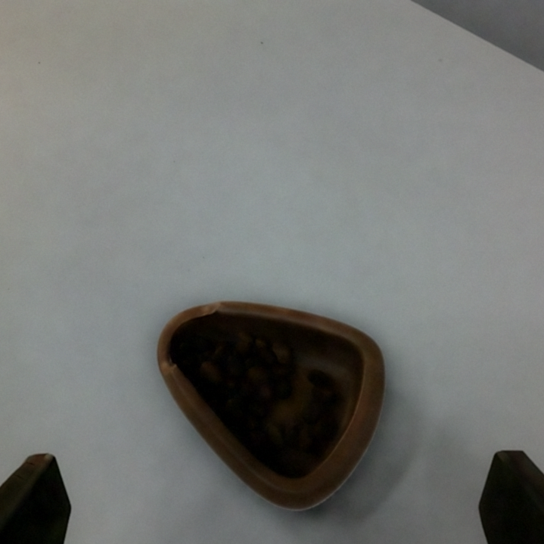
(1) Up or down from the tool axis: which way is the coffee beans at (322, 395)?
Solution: down
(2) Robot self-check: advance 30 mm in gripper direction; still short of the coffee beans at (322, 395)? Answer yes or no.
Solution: yes
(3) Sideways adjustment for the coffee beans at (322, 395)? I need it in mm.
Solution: right by 21 mm
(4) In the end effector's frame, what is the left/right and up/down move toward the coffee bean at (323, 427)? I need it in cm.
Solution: right by 2.1 cm, then down by 5.0 cm
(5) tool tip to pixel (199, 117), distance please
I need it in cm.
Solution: 23.8 cm
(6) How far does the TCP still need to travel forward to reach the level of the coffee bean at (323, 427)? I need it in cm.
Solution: 6.5 cm
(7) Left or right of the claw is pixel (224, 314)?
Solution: left
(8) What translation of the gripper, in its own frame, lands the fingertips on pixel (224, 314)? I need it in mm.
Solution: left by 20 mm, then down by 14 mm, then forward by 94 mm
